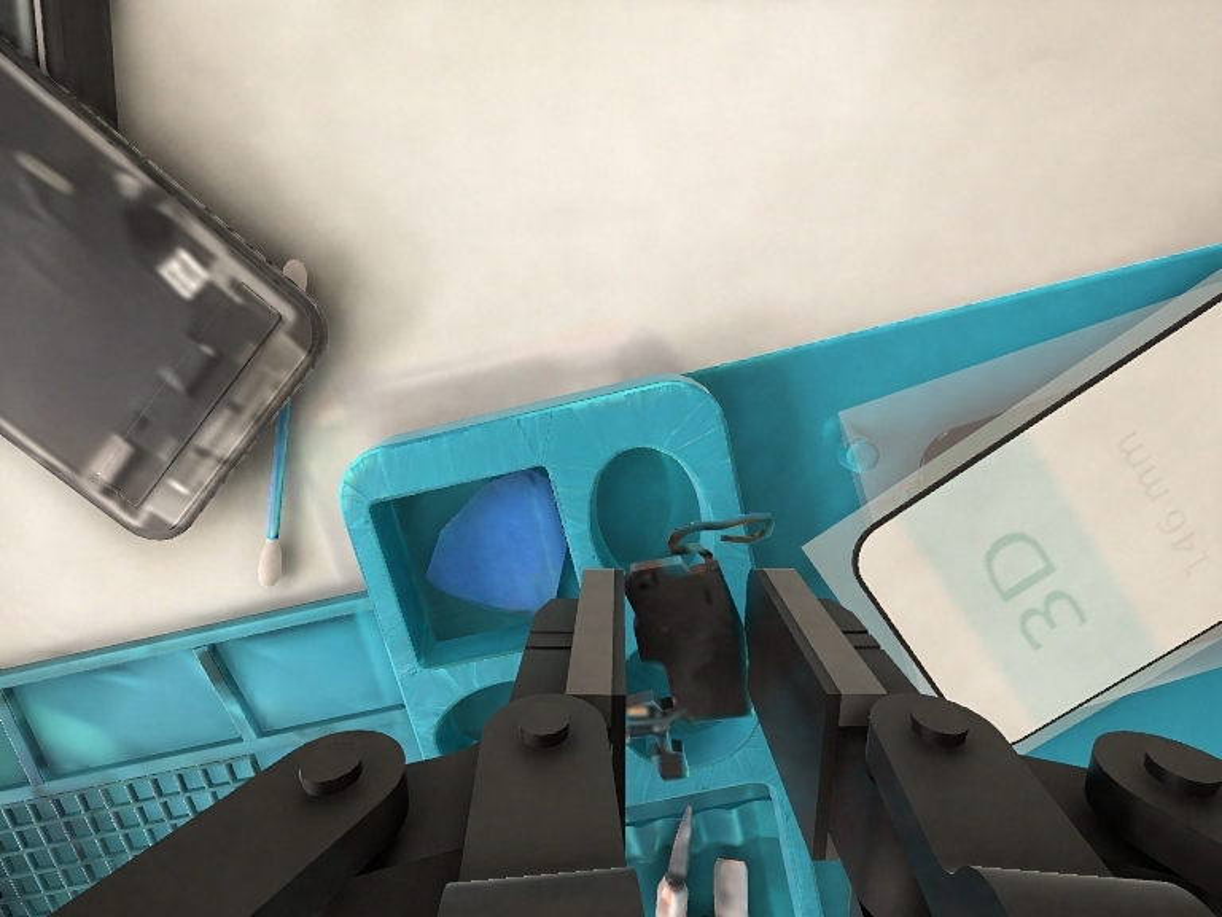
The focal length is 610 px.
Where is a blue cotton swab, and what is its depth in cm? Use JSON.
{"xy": [266, 577], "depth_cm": 14.9}
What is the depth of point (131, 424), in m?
0.134
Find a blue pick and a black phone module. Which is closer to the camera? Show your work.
Blue pick: at (494, 535), depth ≈ 14.7 cm
Black phone module: at (705, 664), depth ≈ 10.3 cm
Comparison: 10.3 < 14.7
Closer to the camera: black phone module
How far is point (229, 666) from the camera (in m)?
0.157
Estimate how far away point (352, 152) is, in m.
0.135
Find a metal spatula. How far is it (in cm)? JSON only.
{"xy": [726, 892], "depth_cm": 16.7}
